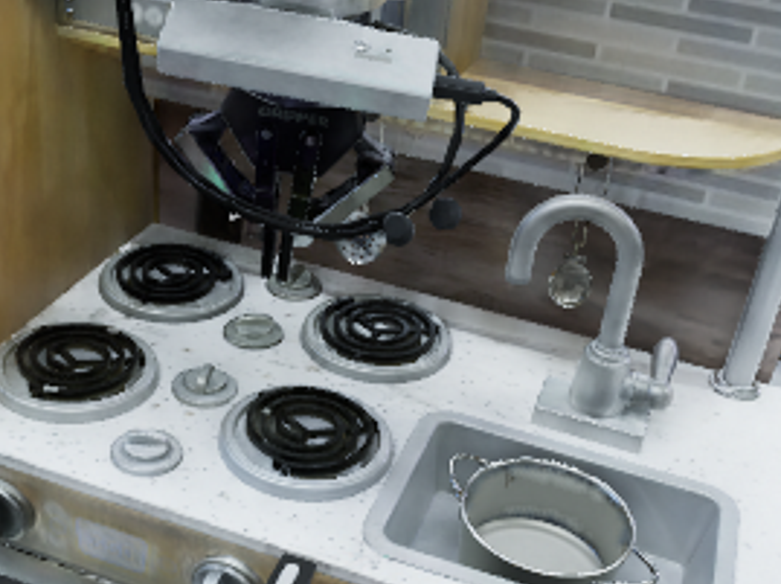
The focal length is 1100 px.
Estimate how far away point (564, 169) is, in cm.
93.2
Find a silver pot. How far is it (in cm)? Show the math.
Position in the image: (547, 553)
Opposite edges: (456, 496), (649, 558)
Apparent size = √((649 − 456)² + (558 − 496)²) = 203 px
Actual size ≈ 14.6 cm
Distance from the camera = focal length × actual size / apparent size = 1100 × 14.6 / 203 = 79.1 cm
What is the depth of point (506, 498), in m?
0.88
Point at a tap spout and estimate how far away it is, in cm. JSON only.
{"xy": [561, 204], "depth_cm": 81.7}
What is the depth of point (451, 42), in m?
0.81
